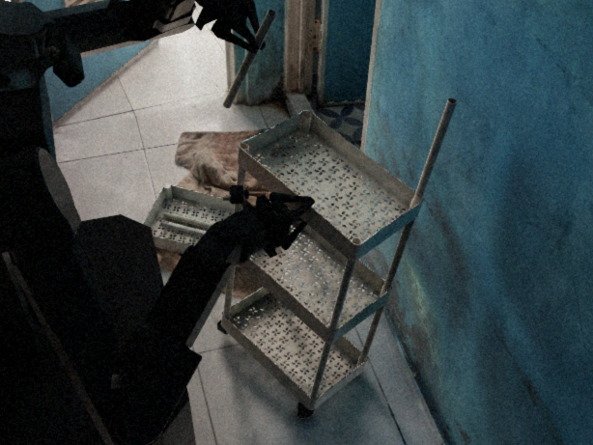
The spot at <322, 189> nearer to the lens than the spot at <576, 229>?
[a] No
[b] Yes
a
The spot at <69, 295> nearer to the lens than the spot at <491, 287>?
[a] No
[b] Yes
b
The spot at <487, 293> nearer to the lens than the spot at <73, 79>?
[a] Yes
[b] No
b
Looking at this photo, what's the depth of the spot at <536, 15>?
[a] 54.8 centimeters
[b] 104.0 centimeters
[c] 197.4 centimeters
b
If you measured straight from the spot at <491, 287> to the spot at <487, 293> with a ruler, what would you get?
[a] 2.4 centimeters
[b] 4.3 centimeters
a
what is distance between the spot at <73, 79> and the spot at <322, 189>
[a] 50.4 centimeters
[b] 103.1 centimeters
a
